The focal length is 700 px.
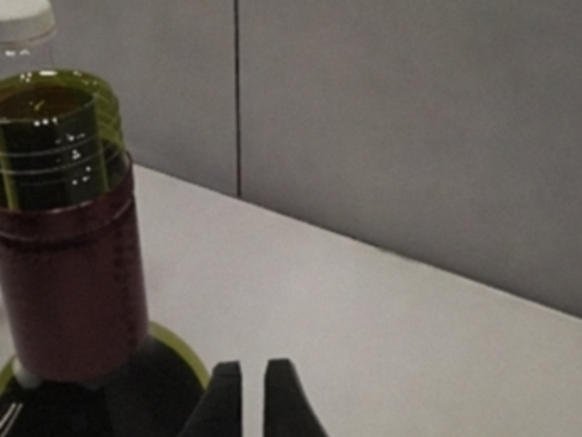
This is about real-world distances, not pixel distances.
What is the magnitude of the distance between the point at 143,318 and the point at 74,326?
1.9 cm

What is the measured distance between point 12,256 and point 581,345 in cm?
36.1

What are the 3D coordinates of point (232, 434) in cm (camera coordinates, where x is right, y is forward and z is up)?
(-0.8, 9.5, -2.8)

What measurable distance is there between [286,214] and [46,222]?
1.282 ft

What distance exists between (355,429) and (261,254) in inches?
5.85

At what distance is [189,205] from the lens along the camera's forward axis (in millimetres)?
526

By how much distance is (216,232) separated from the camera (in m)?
0.50

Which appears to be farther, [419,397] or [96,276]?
[419,397]

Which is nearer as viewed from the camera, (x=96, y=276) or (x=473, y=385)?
(x=96, y=276)

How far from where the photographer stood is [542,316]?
0.43 metres

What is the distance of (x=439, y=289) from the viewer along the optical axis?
452 millimetres

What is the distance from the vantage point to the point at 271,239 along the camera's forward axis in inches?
19.39

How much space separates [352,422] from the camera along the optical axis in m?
0.37

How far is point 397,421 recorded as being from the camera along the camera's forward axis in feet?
1.21

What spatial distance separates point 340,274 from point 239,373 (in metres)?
0.35

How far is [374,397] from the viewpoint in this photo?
1.252 feet

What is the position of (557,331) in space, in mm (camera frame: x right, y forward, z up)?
(155, 423, -65)

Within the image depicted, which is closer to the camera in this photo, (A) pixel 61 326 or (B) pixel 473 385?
(A) pixel 61 326

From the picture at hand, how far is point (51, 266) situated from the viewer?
5.25 inches

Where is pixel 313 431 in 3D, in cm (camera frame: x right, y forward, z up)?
(0.3, 9.6, -2.7)

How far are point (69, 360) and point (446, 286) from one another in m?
0.34
